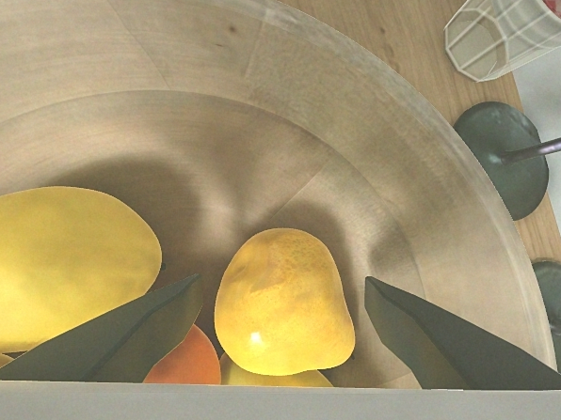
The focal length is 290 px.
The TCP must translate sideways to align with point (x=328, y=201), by 26 mm right.
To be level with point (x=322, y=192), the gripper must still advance 22 mm.
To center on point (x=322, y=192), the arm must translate right.
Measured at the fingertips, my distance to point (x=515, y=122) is 293 mm.
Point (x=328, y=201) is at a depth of 171 mm.
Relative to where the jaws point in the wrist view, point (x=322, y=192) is 54 mm up.
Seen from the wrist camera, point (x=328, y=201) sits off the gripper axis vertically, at 48 mm up.
